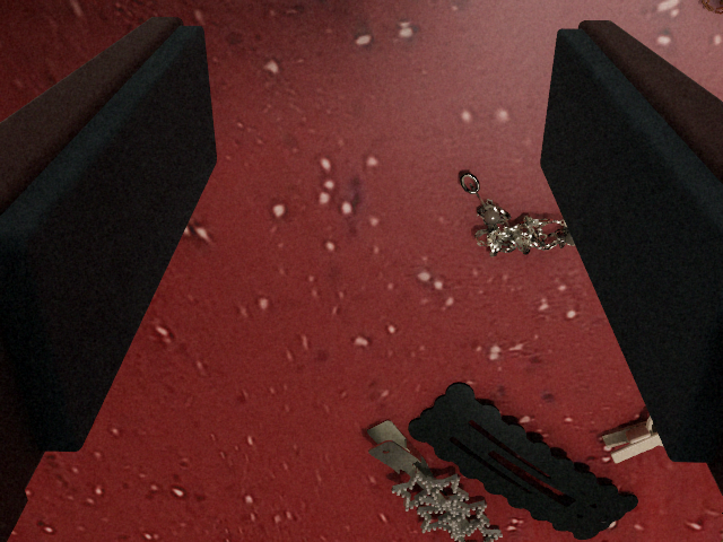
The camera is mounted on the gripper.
From where this photo was taken, how far away is the pale pink rabbit hair clip seen at 647,435?
About 24.3 cm.
From where this photo was taken, how far away is the silver jewelry seen at 493,221?
About 20.9 cm.
From where this photo was taken, how far away is the silver star hair clip seen at 390,453?
About 24.9 cm.
From where this photo was taken, how far away is the spot at 425,509?
About 26.6 cm.
